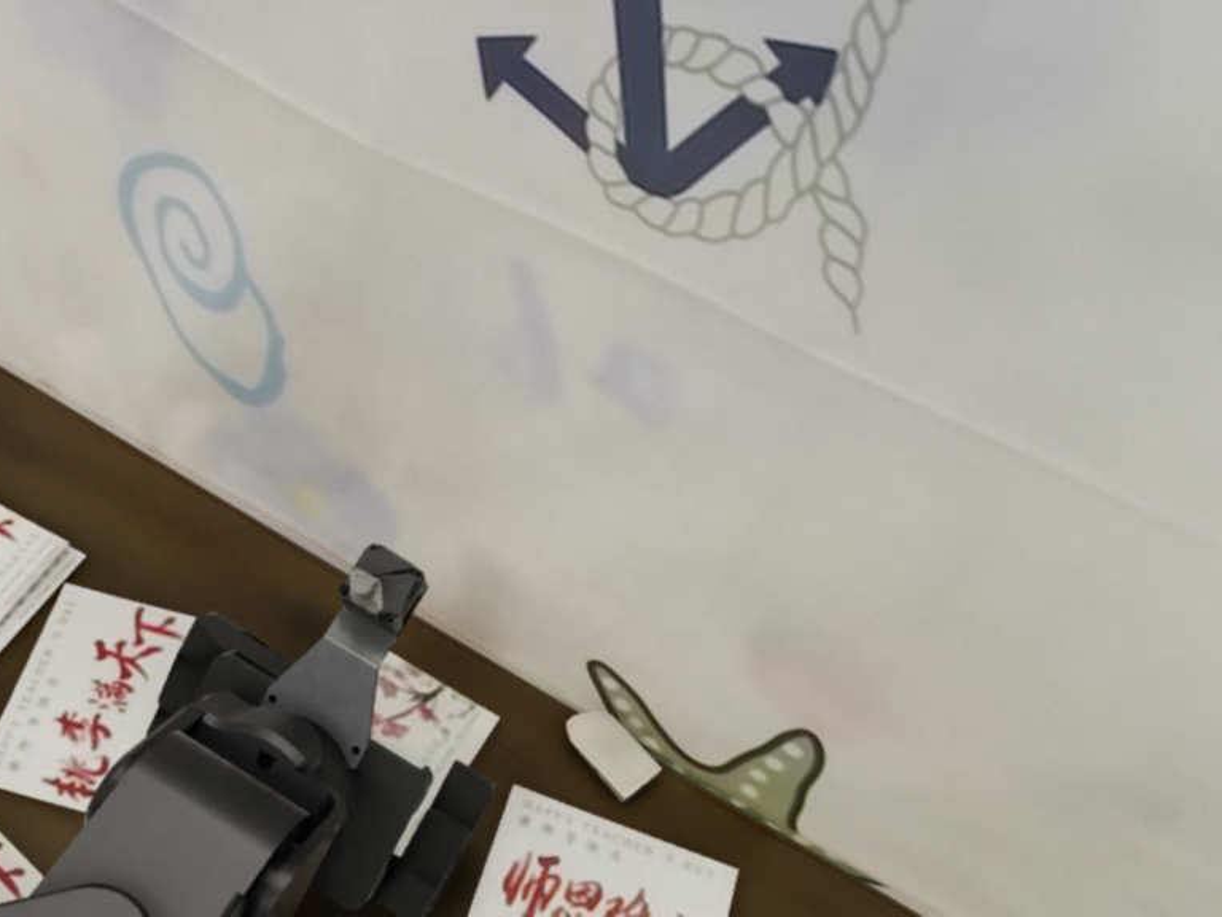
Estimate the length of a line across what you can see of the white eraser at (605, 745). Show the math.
True span ≈ 4.6 cm
Endpoints: (577, 714), (642, 786)
Span in pixels = √((642 - 577)² + (786 - 714)²) = 97 px
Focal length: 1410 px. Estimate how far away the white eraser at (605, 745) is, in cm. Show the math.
Distance from the camera = focal length · true span / span in pixels = 1410 · 4.6 / 97 = 66.9 cm
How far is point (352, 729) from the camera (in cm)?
56.1
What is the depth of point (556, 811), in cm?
66.4
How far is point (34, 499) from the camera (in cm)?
74.1
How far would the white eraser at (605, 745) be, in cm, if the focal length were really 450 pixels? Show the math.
Distance from the camera = focal length · true span / span in pixels = 450 · 4.6 / 97 = 21.3 cm
